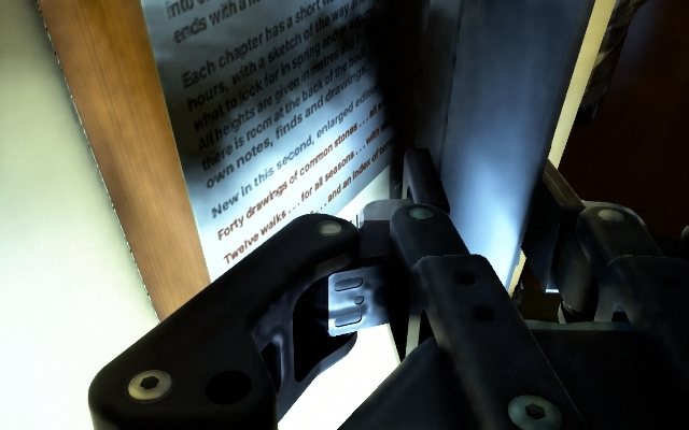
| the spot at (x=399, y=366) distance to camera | 8.8 centimetres |
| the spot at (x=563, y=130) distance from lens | 50.3 centimetres |
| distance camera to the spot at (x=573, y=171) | 193.0 centimetres |
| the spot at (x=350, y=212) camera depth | 17.5 centimetres |
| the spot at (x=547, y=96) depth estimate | 12.2 centimetres |
